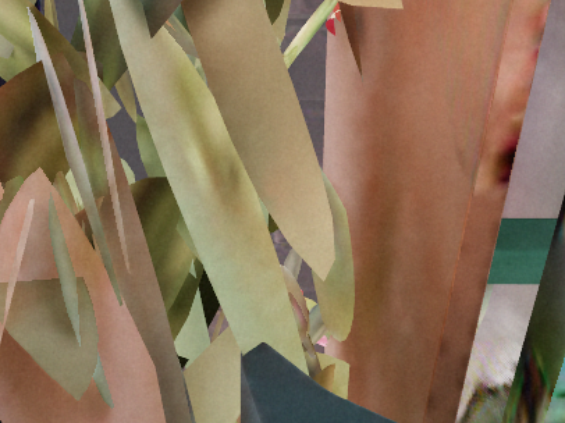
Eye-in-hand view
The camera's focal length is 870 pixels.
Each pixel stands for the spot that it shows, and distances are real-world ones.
From point (x=31, y=61) to point (x=418, y=384) it is 9 centimeters.
From point (x=31, y=149) to point (x=523, y=36) it is 6 centimeters.
From point (x=234, y=294) to point (x=372, y=224) it is 12 centimeters.
The distance from the camera to point (x=418, y=384) comes out to 17 centimeters.
The camera depth at point (x=31, y=149) is 11 centimeters.
The z-distance from the camera to point (x=31, y=61) is 14 centimeters.
